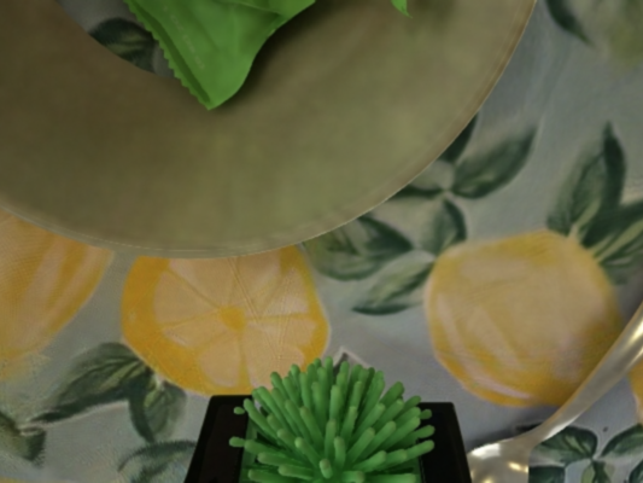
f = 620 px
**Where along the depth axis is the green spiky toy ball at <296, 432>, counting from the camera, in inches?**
3.7 in

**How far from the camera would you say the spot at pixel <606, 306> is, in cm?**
21.4 cm

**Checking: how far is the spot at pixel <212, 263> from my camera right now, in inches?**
8.3 in

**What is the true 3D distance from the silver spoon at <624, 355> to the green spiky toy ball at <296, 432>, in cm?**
15.3 cm

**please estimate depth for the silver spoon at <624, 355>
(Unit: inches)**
8.1 in

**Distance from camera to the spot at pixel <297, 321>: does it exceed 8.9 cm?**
yes

